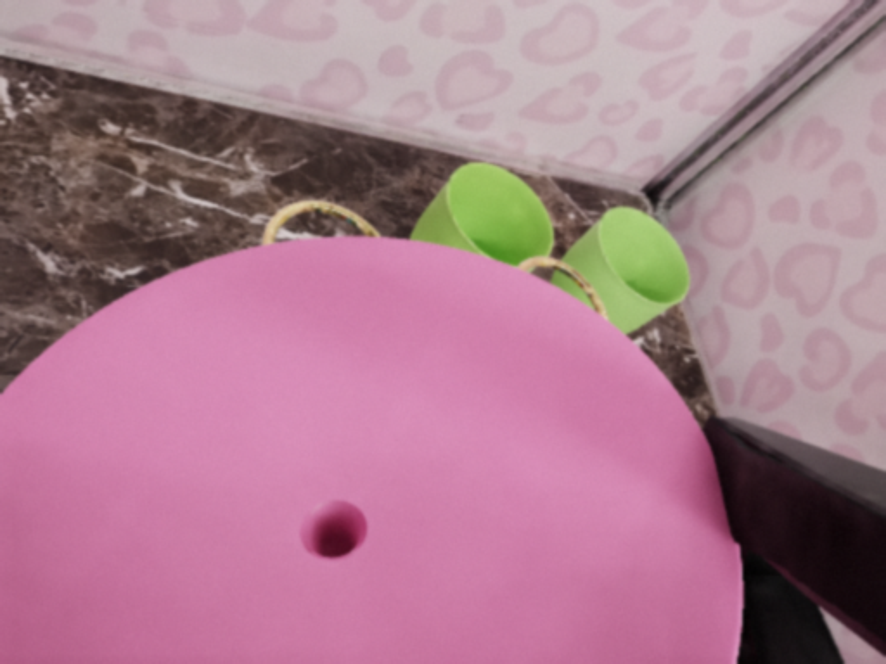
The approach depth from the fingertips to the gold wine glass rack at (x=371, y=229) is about 25.3 cm.
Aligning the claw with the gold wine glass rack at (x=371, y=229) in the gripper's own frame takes 1.6 cm to the left and 5.9 cm down.
